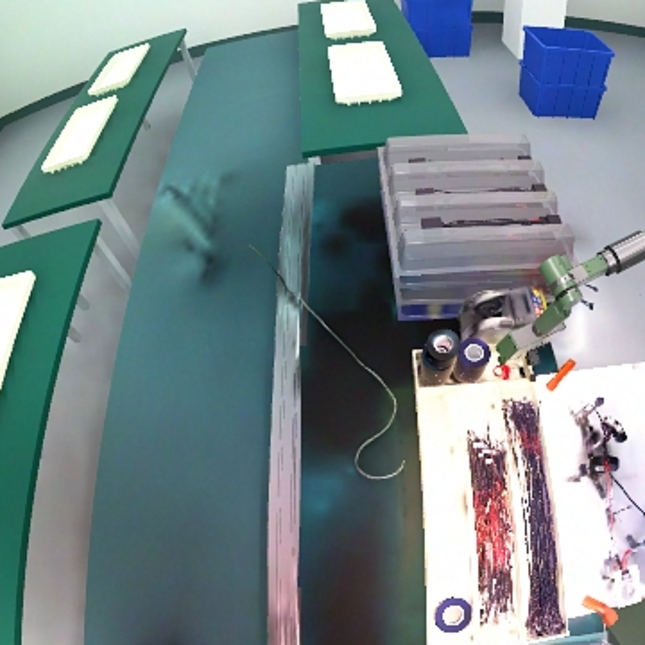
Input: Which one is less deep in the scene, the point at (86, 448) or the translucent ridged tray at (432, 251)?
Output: translucent ridged tray at (432, 251)
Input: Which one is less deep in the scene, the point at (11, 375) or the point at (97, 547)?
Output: point at (97, 547)
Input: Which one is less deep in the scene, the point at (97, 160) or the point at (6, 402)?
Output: point at (6, 402)
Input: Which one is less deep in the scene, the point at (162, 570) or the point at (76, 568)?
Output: point at (162, 570)
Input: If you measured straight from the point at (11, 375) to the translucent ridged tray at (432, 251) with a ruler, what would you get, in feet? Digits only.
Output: 4.6
